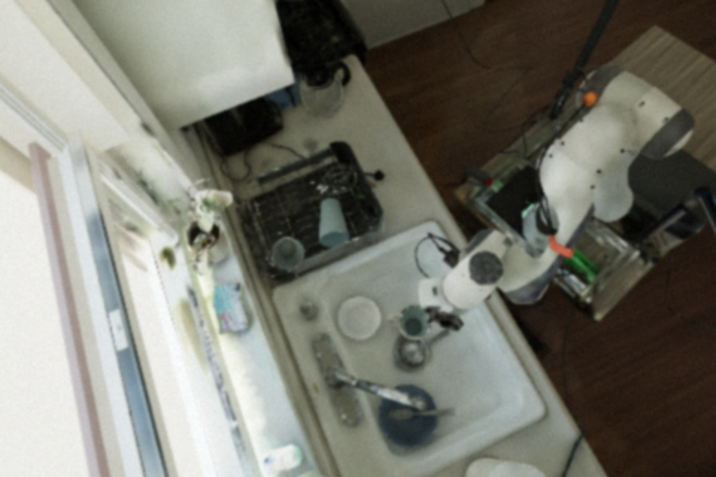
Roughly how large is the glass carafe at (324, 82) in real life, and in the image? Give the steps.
Physical span ≈ 17.9 cm
Opposite edges: (313, 114), (331, 62)
Apparent span = sqrt((331 - 313)^2 + (114 - 62)^2) = 55 px
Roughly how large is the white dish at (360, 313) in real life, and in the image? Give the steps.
Physical span ≈ 13.7 cm
Opposite edges: (358, 296), (358, 339)
Apparent span = 339 - 296 = 43 px
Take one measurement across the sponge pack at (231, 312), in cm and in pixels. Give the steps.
Physical span ≈ 13.8 cm
Opposite edges: (224, 279), (236, 333)
Apparent span = sqrt((236 - 224)^2 + (333 - 279)^2) = 55 px
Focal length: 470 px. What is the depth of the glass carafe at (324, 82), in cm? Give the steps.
Distance from the camera = focal length * physical span / apparent span = 470 * 17.9 / 55 = 153.0 cm
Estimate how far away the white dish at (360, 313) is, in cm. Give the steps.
Distance from the camera = focal length * physical span / apparent span = 470 * 13.7 / 43 = 149.7 cm
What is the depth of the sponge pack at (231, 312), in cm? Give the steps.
Distance from the camera = focal length * physical span / apparent span = 470 * 13.8 / 55 = 117.9 cm
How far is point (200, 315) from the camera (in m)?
1.069
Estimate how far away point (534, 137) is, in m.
1.682
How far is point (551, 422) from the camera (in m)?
1.222
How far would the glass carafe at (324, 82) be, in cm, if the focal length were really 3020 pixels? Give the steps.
Distance from the camera = focal length * physical span / apparent span = 3020 * 17.9 / 55 = 982.9 cm
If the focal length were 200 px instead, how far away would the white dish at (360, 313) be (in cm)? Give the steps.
Distance from the camera = focal length * physical span / apparent span = 200 * 13.7 / 43 = 63.7 cm
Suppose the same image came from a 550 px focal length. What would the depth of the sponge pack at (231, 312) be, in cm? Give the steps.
Distance from the camera = focal length * physical span / apparent span = 550 * 13.8 / 55 = 138.0 cm
